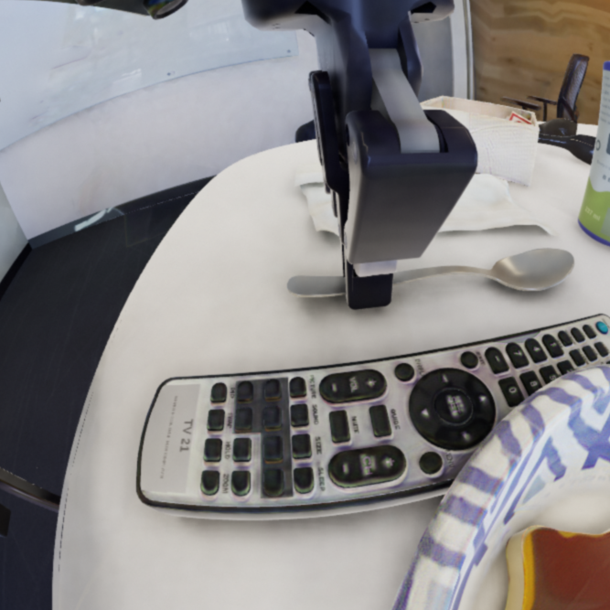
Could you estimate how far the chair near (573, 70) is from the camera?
979 millimetres
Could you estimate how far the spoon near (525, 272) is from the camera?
168 millimetres
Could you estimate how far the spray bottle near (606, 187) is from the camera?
161 millimetres
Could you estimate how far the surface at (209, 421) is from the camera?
96 millimetres
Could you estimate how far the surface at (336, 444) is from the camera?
90 millimetres
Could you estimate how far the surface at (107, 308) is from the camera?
1367 millimetres
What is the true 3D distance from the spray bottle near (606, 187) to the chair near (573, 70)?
1807 millimetres
